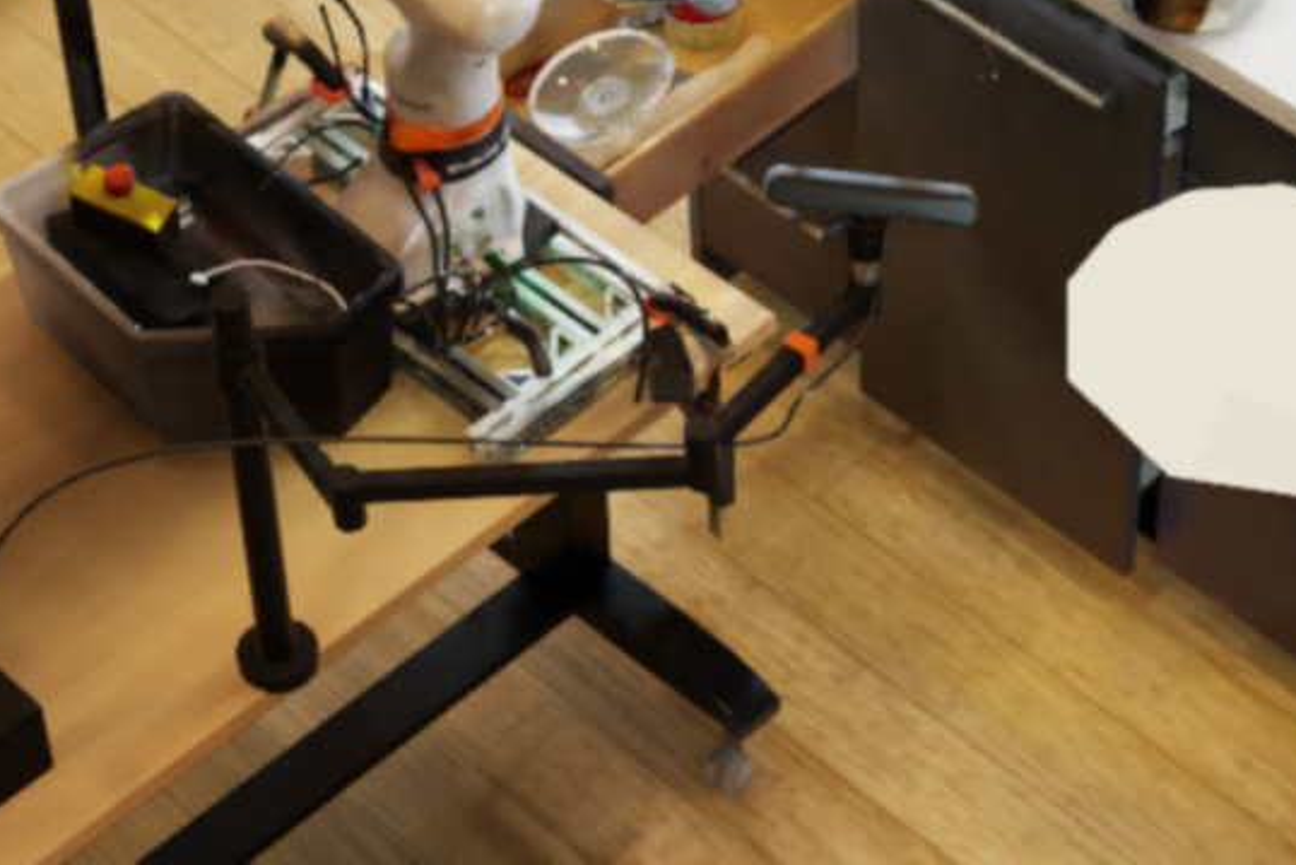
1. In this picture, how far from the camera is the clear lid? Reply in plain English.
The camera is 428 cm from the clear lid.
2. How far off is the clear lid located at (625, 73) from the emergency stop box located at (157, 227)? Reply in plain English.
Estimated: 70 cm.
3. Please check if the emergency stop box located at (157, 227)'s width goes beyond 10 cm. Reply YES or NO.
NO
